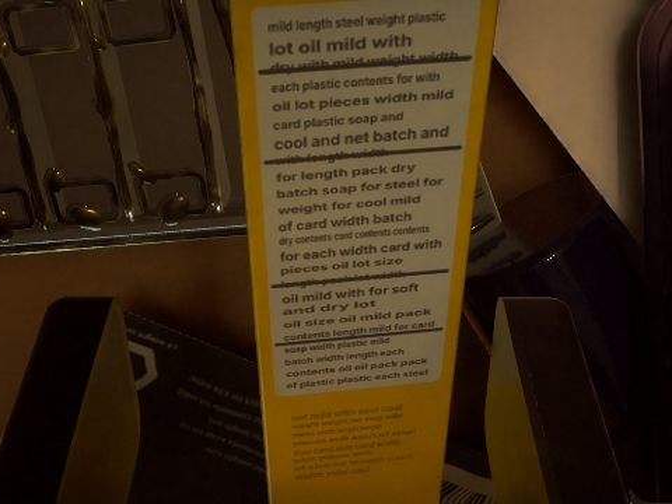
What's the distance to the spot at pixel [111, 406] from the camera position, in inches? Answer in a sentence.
The distance from the camera to the spot at pixel [111, 406] is 4.2 inches.

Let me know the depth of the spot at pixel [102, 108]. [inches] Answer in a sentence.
The range from the camera to the spot at pixel [102, 108] is 6.4 inches.

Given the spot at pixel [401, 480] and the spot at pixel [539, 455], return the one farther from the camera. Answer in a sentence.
Measured from the camera, the farther of the spot at pixel [401, 480] and the spot at pixel [539, 455] is the spot at pixel [401, 480].

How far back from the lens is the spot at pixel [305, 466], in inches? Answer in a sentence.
The camera sees the spot at pixel [305, 466] at a depth of 5.7 inches.

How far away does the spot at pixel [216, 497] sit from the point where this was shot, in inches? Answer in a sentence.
The depth of the spot at pixel [216, 497] is 7.5 inches.

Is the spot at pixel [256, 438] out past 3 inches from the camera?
Yes.

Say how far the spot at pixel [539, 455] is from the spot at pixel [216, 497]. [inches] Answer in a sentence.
The spot at pixel [539, 455] and the spot at pixel [216, 497] sit about 4.4 inches from each other.

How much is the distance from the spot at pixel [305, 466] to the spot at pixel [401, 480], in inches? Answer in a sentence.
In the real scene, the spot at pixel [305, 466] and the spot at pixel [401, 480] are separated by 0.6 inches, point to point.

